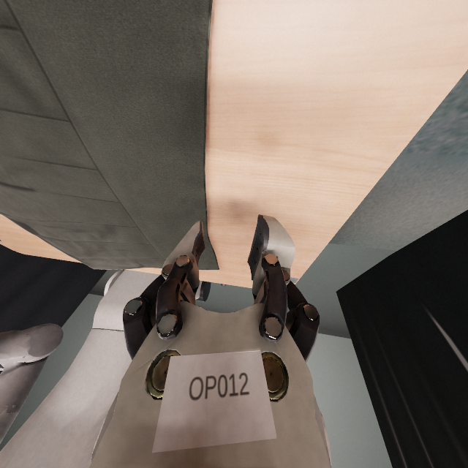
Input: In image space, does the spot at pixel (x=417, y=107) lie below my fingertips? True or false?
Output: false
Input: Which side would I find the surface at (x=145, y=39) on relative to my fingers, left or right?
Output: left
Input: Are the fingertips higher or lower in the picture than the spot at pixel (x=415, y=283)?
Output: higher
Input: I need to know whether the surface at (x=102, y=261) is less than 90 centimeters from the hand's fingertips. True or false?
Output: true
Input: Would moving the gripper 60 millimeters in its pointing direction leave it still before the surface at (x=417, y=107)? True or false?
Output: false
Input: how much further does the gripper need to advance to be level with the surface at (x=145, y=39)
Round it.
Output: 5 centimeters
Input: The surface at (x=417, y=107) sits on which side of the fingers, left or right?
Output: right
